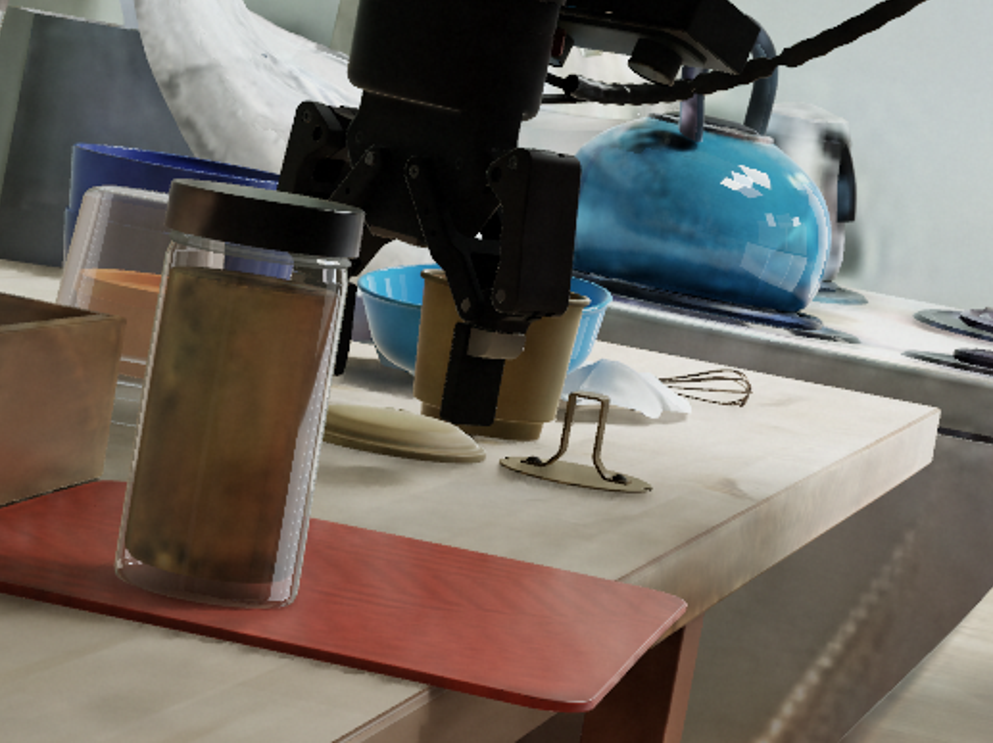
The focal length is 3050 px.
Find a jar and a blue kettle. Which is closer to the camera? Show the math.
Jar: at (275, 363), depth ≈ 77.3 cm
Blue kettle: at (688, 225), depth ≈ 205.0 cm
Compare the depths: 77.3 < 205.0
Closer: jar
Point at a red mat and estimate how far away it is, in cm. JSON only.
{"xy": [440, 611], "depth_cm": 81.9}
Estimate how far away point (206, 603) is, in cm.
77.5
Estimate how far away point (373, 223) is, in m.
1.148
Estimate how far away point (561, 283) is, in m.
1.096
